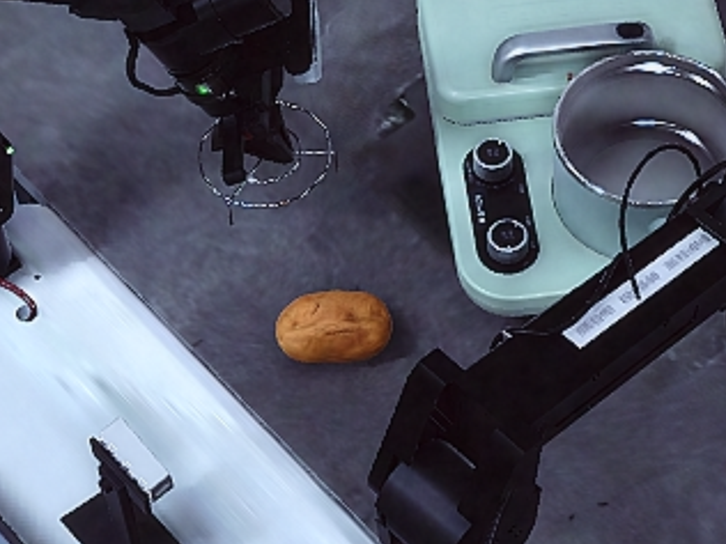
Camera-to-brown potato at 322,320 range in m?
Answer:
1.72 m
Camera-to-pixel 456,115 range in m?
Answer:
1.81 m
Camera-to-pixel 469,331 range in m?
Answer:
1.76 m
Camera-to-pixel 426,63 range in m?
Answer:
1.86 m
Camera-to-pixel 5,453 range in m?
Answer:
1.71 m
